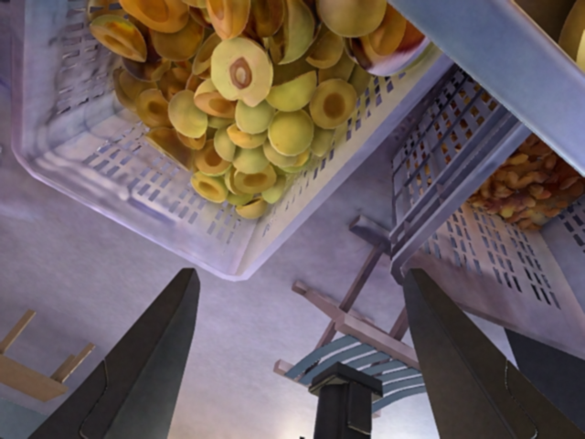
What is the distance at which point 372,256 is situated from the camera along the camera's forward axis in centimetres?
70.1

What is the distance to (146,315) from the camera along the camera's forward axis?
0.276 ft

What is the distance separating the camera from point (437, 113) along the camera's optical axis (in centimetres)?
46.2

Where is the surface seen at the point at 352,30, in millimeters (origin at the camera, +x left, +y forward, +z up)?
(-56, 288, 177)

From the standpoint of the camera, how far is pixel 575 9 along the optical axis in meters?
0.104

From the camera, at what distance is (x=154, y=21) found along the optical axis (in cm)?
34.7

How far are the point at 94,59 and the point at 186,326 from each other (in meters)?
0.480

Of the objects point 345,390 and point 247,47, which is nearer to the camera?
point 247,47

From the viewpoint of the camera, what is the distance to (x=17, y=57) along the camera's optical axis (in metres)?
0.315

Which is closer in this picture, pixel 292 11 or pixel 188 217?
pixel 292 11

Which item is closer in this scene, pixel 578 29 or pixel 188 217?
pixel 578 29

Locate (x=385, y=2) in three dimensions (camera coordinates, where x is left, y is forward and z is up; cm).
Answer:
(-8.2, 27.2, 19.2)

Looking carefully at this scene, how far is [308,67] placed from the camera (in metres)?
0.373

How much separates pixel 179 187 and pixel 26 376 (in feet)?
4.547

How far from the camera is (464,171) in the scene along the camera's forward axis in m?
0.316

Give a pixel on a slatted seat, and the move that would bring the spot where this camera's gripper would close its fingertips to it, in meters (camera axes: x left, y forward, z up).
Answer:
(389, 348), offset (-0.168, 0.433, -0.208)

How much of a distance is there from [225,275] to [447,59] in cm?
39.8

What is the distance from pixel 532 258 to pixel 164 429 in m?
0.649
